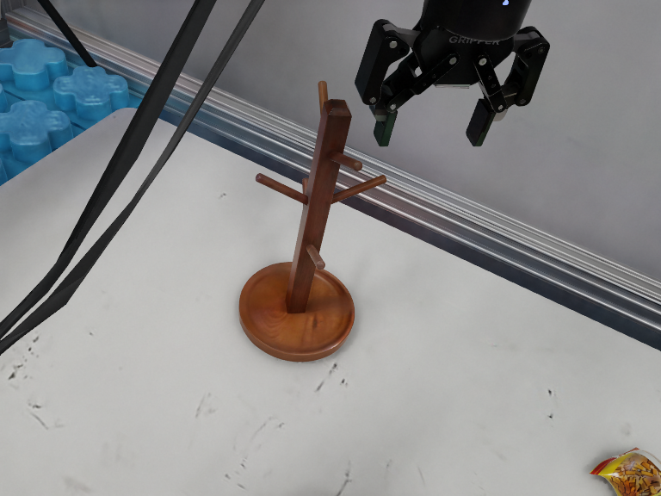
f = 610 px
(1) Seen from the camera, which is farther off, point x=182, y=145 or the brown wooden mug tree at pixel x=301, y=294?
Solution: point x=182, y=145
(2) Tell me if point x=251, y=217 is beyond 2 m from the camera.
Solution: Nope
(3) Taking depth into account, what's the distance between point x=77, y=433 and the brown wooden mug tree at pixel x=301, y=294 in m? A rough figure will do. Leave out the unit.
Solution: 0.29
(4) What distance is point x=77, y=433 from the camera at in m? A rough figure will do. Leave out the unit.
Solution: 0.63
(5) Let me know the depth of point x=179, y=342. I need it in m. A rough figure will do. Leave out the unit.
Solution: 0.73
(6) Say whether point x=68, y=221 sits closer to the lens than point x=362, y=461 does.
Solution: Nope
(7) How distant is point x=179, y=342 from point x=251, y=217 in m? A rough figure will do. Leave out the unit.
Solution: 0.24
